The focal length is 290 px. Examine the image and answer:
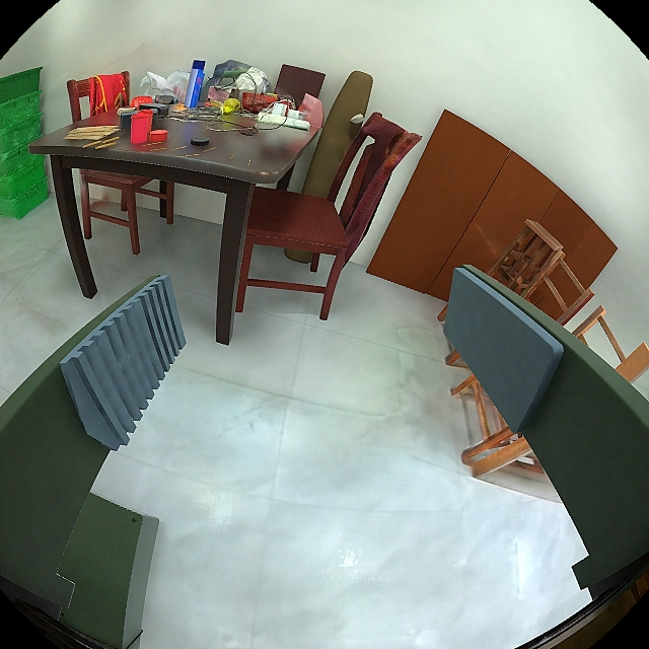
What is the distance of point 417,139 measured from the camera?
760 mm

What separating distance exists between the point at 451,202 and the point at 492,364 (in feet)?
5.468

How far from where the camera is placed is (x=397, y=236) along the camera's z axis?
5.273 ft

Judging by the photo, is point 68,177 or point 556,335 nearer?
point 556,335

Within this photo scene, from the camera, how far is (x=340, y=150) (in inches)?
45.36

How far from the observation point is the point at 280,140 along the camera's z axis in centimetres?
79.5

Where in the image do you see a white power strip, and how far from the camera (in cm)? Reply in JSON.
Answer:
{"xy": [301, 125], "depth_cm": 96.8}

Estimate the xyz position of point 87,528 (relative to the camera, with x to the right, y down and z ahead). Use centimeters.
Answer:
(-55.2, 47.6, 38.6)

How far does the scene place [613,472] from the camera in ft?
0.080

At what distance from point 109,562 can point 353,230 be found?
126.5 centimetres

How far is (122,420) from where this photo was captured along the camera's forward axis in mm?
51

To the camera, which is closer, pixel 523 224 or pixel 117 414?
pixel 117 414

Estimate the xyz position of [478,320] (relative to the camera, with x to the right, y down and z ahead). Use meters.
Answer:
(0.040, -0.001, 0.068)

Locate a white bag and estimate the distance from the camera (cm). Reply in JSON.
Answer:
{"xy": [258, 74], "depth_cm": 90.5}

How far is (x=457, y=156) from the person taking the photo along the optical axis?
1233 millimetres

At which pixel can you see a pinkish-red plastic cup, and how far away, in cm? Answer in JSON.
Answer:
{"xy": [137, 136], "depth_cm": 52.5}

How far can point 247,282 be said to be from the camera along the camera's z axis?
3.803 ft

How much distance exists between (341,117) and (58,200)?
120.3 centimetres

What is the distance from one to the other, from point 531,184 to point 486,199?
0.330 m

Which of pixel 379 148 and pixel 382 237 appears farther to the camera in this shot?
pixel 382 237
